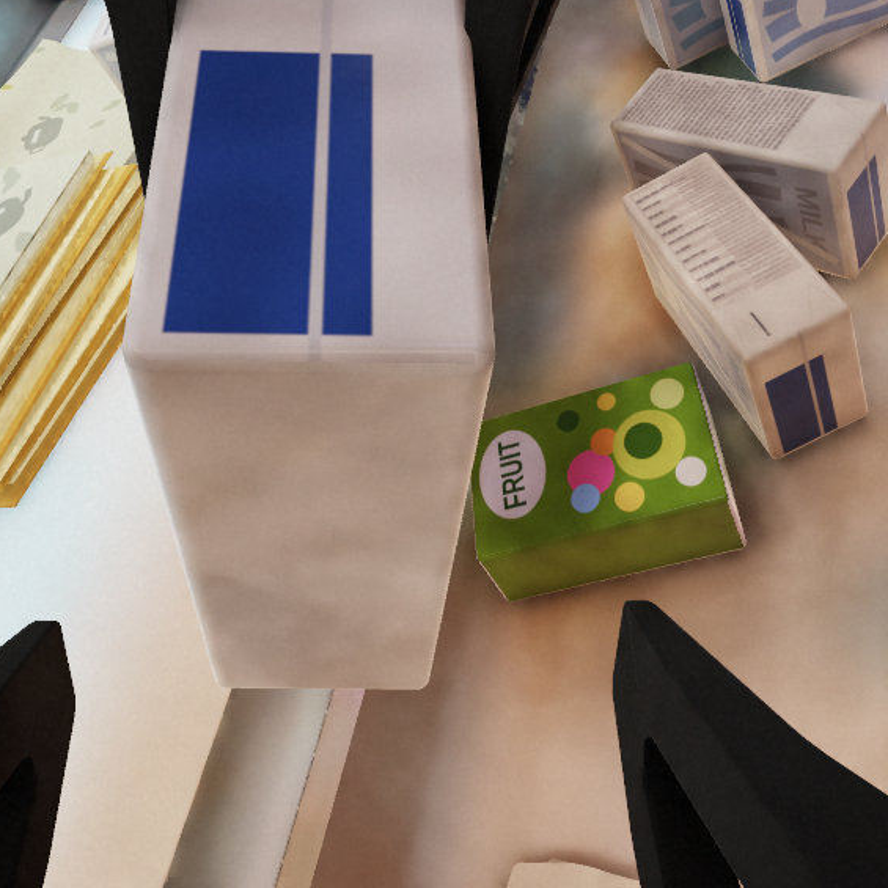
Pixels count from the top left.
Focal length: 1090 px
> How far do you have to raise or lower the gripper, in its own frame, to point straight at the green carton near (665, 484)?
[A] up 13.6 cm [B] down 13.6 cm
B
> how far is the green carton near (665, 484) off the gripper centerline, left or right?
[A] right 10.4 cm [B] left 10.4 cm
A
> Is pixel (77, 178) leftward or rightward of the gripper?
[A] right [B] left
B
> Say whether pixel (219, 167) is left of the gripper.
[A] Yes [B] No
A
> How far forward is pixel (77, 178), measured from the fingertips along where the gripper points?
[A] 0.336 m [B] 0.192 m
A
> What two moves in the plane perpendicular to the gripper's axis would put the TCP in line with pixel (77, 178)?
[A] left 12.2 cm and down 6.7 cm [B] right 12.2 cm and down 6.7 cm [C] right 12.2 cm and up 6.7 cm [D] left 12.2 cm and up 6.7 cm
A
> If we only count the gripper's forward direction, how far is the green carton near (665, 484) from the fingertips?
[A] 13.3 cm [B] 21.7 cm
B
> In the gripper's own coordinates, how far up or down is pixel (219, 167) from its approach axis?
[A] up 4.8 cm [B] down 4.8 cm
A
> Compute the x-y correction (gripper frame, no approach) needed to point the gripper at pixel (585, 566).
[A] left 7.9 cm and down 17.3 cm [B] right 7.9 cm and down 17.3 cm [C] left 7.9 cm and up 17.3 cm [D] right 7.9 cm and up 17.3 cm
B
